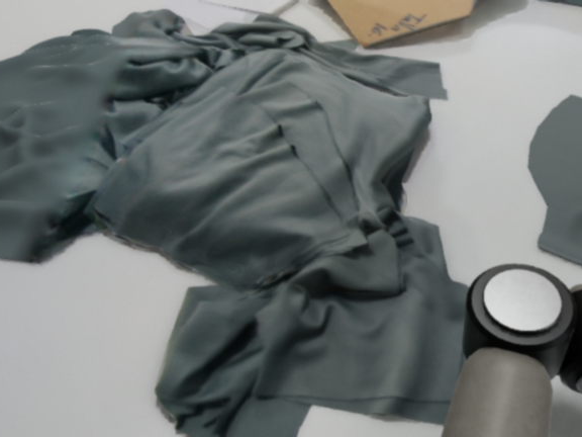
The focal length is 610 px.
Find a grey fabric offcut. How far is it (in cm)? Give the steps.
Pixel: (168, 25)
Edges: (119, 22), (187, 25)
Apparent size = √((187 − 119)² + (25 − 22)²) = 68 px
True size ≈ 8.6 cm
Depth = focal length × true size ÷ apparent size = 610 × 8.6 ÷ 68 = 77.1 cm
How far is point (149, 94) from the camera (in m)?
0.639
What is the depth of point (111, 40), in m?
0.712
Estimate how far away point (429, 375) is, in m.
0.474
